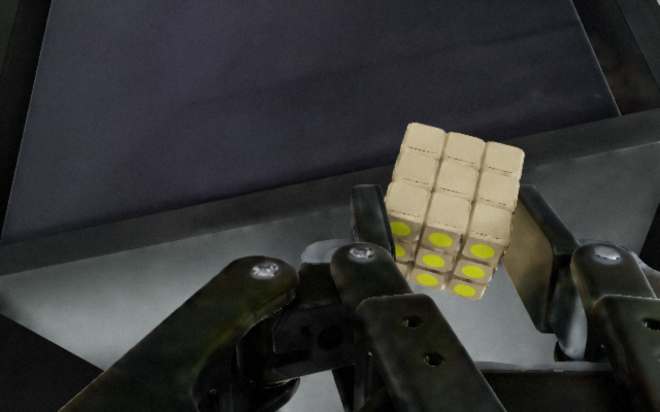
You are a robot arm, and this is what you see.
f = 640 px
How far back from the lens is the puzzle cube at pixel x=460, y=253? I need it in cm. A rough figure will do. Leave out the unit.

16

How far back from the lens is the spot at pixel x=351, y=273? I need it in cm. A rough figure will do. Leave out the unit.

11

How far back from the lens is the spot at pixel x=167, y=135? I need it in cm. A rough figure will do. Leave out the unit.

34

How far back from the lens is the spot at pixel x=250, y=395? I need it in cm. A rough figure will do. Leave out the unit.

12

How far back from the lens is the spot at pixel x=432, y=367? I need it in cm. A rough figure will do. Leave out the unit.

8

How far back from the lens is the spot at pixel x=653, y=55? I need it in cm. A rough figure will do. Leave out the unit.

28

